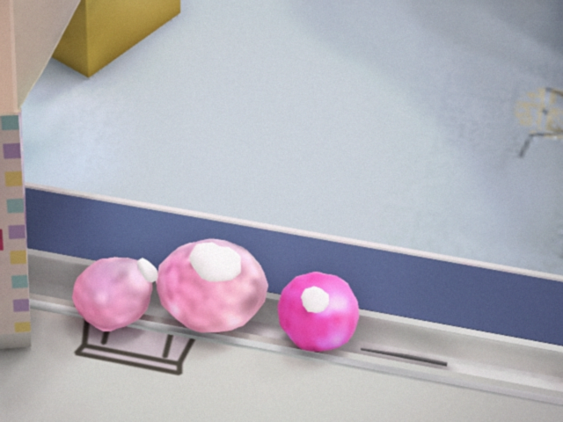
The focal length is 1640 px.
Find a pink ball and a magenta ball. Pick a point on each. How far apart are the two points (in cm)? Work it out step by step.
Pink ball: at (106, 301), depth: about 51.7 cm
Magenta ball: at (322, 319), depth: about 51.5 cm
Gap in the image plane: about 6.8 cm
Depth gap = 51.7 - 51.5 = 0.2 cm
Distance = sqrt(gap in the image plane^2 + depth gap^2) = sqrt(6.8^2 + 0.2^2) = 6.8 cm
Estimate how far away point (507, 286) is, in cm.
54.8
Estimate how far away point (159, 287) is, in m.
0.527
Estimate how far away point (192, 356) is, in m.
0.522
